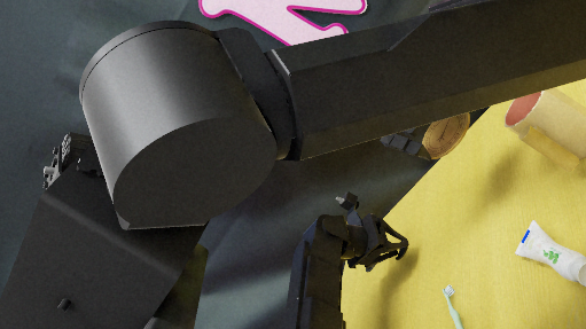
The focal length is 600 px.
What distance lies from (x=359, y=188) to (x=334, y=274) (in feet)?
1.517

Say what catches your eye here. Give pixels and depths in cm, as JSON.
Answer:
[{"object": "beige cup", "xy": [549, 124], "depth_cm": 85.2}, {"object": "white toothpaste tube", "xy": [551, 255], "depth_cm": 75.5}]

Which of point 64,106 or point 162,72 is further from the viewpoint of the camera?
point 64,106

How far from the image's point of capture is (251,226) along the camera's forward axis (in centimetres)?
151.0

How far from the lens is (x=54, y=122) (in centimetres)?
135.2

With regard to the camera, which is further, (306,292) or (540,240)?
(306,292)

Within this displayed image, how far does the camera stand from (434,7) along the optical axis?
0.651 meters

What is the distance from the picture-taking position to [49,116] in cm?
134.3

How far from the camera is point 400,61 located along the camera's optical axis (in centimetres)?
45.2

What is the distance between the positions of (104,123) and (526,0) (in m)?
0.347

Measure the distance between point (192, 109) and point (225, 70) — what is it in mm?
55

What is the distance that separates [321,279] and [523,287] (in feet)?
1.014

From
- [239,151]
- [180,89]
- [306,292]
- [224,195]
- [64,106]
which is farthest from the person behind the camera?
[64,106]

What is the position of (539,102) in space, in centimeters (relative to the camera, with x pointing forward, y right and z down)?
(84.5, 33.6, -8.5)

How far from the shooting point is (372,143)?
1363 mm

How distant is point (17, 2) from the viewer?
1177mm

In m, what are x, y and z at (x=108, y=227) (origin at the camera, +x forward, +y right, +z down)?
(0.431, -0.135, 0.046)

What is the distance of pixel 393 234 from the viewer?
116.9 centimetres
